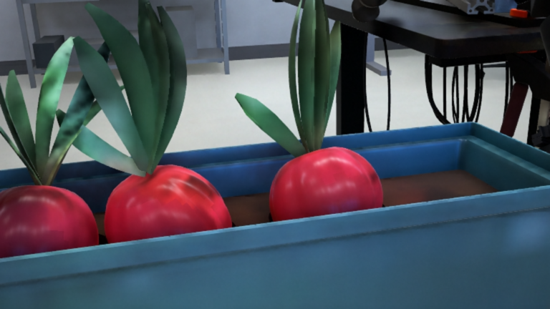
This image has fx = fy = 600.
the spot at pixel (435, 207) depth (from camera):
216 millimeters.
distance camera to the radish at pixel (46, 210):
219 millimeters.
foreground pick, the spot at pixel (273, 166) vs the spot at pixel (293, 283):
The spot at pixel (293, 283).
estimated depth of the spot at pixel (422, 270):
228 millimeters.
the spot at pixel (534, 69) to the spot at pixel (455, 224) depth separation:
595 millimeters.
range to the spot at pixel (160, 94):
237 millimeters.
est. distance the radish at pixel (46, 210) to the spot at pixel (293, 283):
95 millimeters.
